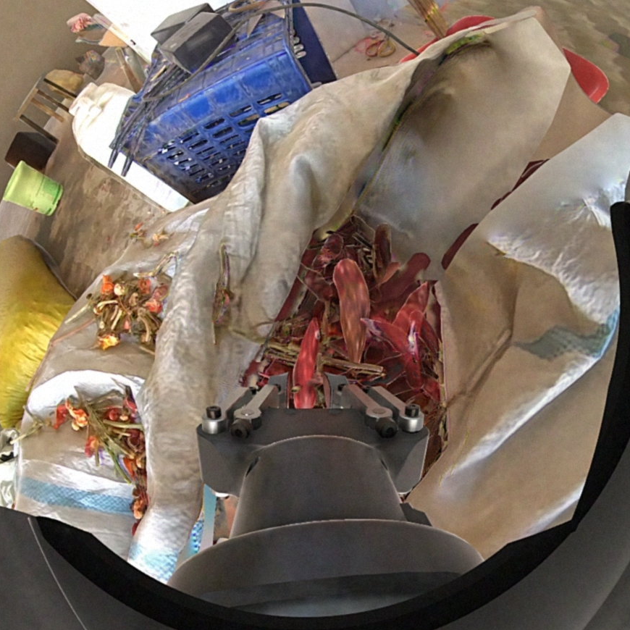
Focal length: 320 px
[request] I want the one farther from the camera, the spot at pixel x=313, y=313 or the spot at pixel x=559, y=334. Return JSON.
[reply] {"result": "spot at pixel x=313, y=313"}
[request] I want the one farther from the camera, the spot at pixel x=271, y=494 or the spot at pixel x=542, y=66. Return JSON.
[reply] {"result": "spot at pixel x=542, y=66"}
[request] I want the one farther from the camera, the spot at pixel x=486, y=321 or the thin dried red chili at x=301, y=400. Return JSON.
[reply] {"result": "thin dried red chili at x=301, y=400"}
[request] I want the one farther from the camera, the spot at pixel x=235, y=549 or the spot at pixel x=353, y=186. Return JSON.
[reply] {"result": "spot at pixel x=353, y=186"}
